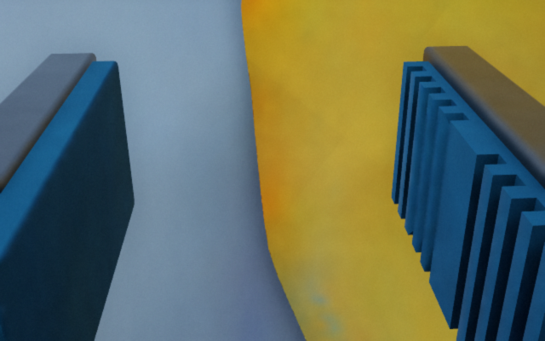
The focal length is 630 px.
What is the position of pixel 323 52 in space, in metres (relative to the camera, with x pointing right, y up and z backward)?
(0.010, 0.023, -0.121)

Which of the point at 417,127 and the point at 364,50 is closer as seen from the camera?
the point at 417,127

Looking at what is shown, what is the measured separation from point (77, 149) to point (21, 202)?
0.014 m

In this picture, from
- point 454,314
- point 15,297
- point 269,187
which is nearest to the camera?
point 15,297

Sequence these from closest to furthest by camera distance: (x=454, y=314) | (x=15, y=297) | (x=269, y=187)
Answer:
(x=15, y=297) < (x=454, y=314) < (x=269, y=187)

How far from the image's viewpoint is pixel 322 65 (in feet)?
0.399

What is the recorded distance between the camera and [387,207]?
12.3cm

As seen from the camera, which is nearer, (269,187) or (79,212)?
(79,212)

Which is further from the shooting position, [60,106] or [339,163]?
[339,163]

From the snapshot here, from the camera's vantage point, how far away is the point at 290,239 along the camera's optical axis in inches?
4.69

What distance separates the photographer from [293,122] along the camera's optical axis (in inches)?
4.77

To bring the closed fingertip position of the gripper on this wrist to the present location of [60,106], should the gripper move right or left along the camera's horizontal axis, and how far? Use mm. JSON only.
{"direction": "left", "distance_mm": 21}

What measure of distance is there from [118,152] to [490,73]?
4.6cm

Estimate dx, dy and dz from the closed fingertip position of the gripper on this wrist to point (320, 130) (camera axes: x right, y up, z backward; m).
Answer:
(0.011, 0.002, -0.036)

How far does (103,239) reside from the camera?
0.229ft

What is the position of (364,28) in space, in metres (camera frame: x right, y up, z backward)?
(0.018, 0.027, -0.122)

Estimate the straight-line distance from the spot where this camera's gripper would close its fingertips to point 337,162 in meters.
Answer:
0.038

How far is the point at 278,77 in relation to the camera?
12.1 cm

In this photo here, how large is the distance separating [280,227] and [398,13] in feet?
0.155

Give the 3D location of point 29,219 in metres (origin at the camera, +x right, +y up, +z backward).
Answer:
(-0.018, -0.004, -0.046)

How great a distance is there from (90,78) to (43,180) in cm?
2.6

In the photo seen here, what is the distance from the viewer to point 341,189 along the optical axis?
12.1 centimetres

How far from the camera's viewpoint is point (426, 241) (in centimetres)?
7.3

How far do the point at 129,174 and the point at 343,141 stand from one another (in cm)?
5.0

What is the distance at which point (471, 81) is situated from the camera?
70 mm

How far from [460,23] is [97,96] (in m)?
0.079

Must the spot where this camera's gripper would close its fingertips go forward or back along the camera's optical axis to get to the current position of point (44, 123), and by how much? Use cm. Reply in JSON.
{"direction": "back", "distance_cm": 2.6}
